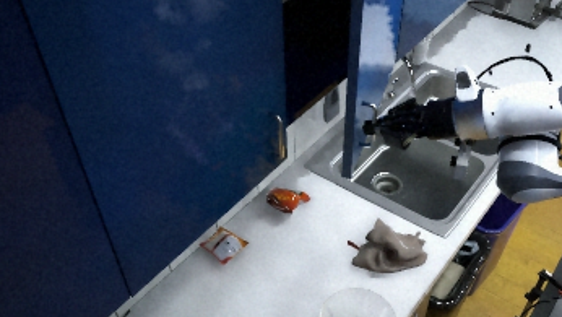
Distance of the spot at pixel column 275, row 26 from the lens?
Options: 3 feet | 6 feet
3 feet
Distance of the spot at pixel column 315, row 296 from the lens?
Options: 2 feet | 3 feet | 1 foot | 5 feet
5 feet
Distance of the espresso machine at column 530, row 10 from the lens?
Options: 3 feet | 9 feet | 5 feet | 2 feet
9 feet
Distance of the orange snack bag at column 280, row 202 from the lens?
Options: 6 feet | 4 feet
6 feet
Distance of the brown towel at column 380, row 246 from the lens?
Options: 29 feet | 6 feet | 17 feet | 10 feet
6 feet
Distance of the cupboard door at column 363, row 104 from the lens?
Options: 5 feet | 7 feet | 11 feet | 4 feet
4 feet
